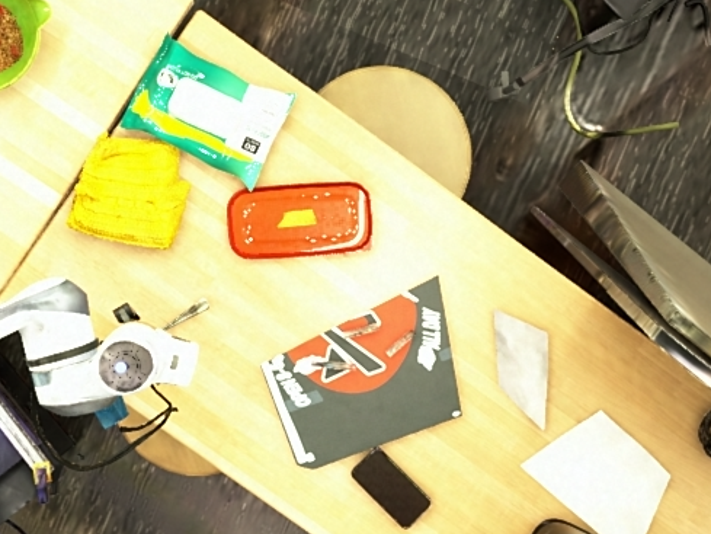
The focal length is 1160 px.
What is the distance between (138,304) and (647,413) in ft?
2.84

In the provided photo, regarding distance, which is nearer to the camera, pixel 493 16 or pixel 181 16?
pixel 181 16

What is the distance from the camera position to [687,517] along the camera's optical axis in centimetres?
198.7

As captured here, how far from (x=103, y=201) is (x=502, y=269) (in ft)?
2.17

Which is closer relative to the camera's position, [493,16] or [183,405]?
[183,405]

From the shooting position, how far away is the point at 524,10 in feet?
9.54

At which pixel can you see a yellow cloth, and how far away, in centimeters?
(138, 178), 185.7 centimeters

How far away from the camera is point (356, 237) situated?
1911 millimetres

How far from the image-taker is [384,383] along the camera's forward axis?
6.335ft

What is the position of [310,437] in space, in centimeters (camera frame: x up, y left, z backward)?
(-28.2, 7.6, -192.6)

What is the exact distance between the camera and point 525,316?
6.400ft

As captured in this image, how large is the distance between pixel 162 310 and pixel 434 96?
67.5cm

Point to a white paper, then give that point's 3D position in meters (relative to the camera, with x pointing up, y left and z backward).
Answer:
(601, 486), at (-0.366, -0.407, -1.970)

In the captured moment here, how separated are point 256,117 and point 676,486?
3.048 ft

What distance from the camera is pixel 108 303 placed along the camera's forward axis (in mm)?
1897

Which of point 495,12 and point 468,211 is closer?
point 468,211

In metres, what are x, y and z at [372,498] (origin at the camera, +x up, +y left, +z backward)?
(-0.383, -0.028, -1.931)

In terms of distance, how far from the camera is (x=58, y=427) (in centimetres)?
277.5

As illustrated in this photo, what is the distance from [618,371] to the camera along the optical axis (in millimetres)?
1967
